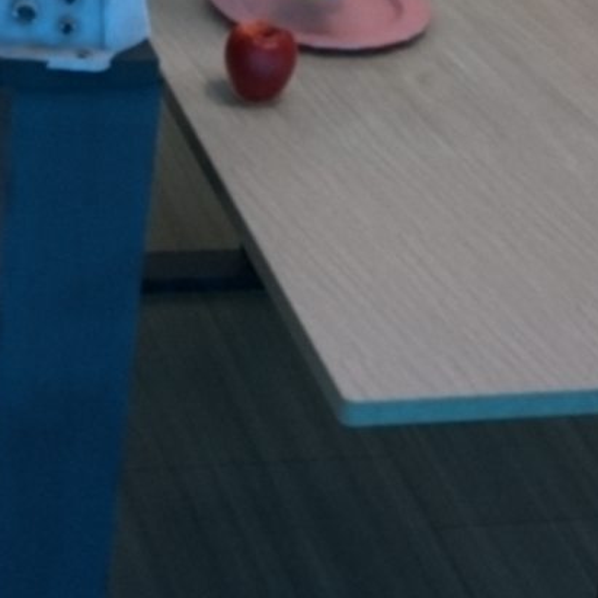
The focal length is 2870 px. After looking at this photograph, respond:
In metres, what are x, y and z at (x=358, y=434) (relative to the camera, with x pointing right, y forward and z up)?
(0.076, 3.663, -0.173)

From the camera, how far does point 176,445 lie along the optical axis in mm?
3586

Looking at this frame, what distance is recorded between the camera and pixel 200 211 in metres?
4.138

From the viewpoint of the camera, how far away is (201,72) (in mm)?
2952

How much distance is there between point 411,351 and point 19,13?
472 mm

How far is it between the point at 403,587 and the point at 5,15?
106.1cm

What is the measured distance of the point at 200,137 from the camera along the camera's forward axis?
2.820 m

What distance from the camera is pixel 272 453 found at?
11.808 ft

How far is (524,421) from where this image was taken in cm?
374.1

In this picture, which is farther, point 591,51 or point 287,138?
point 591,51

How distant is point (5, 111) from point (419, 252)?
0.407 meters

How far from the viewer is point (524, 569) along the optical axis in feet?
11.293

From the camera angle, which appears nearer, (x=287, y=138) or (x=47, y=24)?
(x=47, y=24)

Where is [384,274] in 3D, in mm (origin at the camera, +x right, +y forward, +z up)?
(79, 2622, 23)

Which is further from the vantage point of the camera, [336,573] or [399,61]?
[336,573]

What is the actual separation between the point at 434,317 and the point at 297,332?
4.94 inches

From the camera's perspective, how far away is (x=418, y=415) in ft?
8.026
